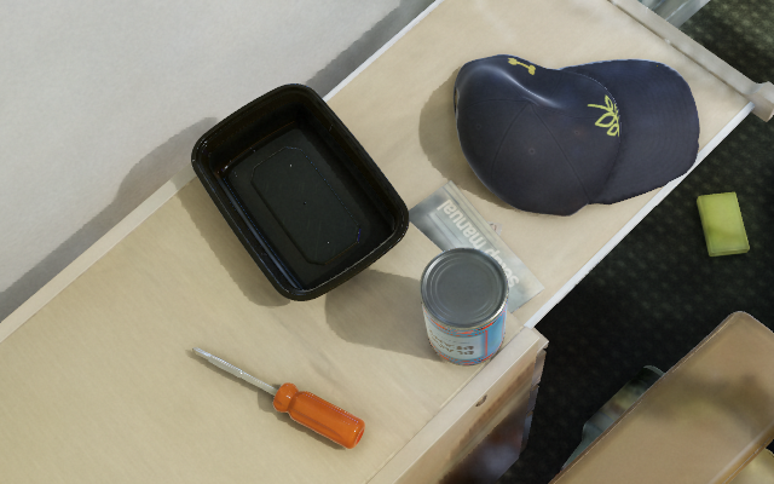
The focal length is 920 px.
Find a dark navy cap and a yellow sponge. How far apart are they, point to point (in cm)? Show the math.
Dark navy cap: at (635, 113), depth ≈ 95.5 cm
Yellow sponge: at (717, 237), depth ≈ 163.3 cm
Offset in the image plane ≈ 35.4 cm
Depth offset = 163.3 - 95.5 = 67.8 cm
Distance = sqrt(offset in the image plane^2 + depth offset^2) = sqrt(35.4^2 + 67.8^2) = 76.5 cm
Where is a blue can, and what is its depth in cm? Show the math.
Location: (451, 306)
Edges: (422, 306), (506, 306)
Apparent span = 506 - 422 = 84 px
True span ≈ 7.0 cm
Distance from the camera = focal length * true span / apparent span = 920 * 7.0 / 84 = 76.7 cm
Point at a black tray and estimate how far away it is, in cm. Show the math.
Location: (271, 170)
Edges: (236, 236), (361, 145)
Apparent span = sqrt((361 - 236)^2 + (236 - 145)^2) = 155 px
True span ≈ 15.4 cm
Distance from the camera = focal length * true span / apparent span = 920 * 15.4 / 155 = 91.4 cm
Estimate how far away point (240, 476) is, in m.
0.85
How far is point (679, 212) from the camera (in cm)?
168.6
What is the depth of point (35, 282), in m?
1.11
